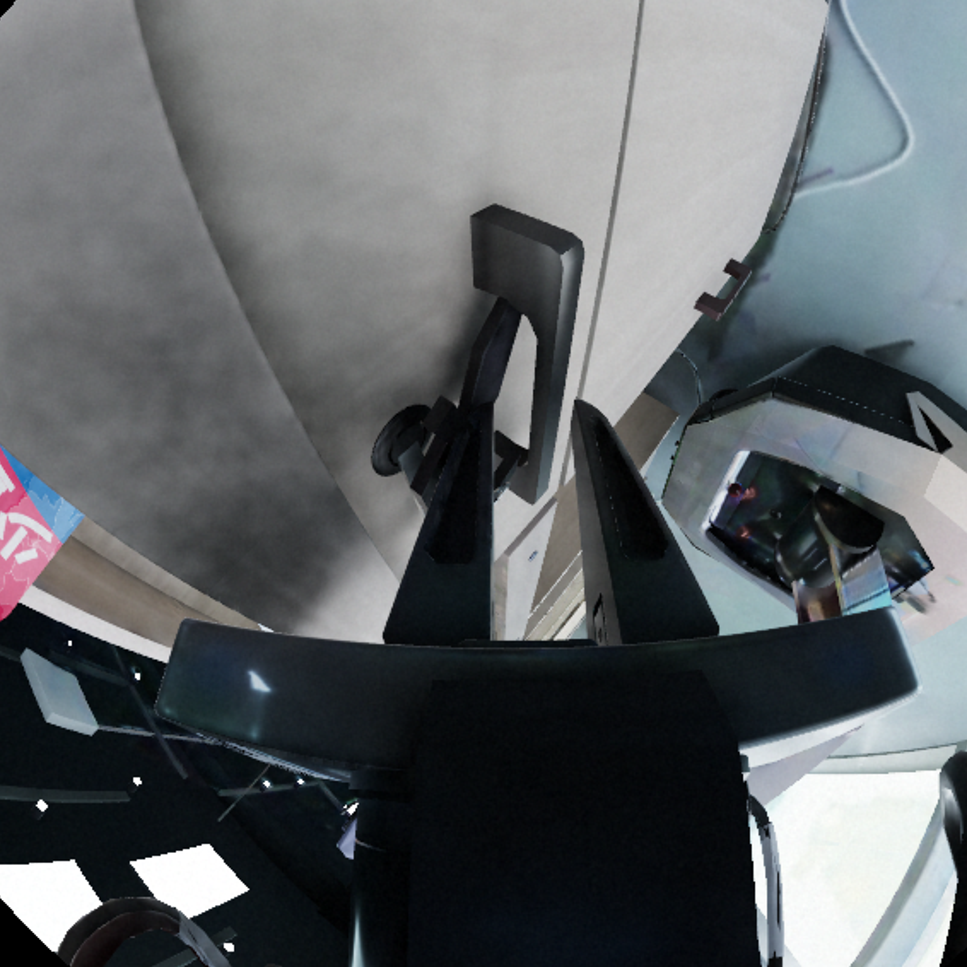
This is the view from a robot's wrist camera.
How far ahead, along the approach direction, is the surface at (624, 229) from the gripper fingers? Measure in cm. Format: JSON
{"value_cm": 7.4}
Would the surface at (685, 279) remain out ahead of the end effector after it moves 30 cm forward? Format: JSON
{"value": false}
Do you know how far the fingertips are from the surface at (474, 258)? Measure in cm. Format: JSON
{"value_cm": 4.3}
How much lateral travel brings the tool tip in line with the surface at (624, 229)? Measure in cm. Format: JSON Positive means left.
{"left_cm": -3.6}
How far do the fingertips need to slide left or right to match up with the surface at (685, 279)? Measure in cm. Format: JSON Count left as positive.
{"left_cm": -11.1}
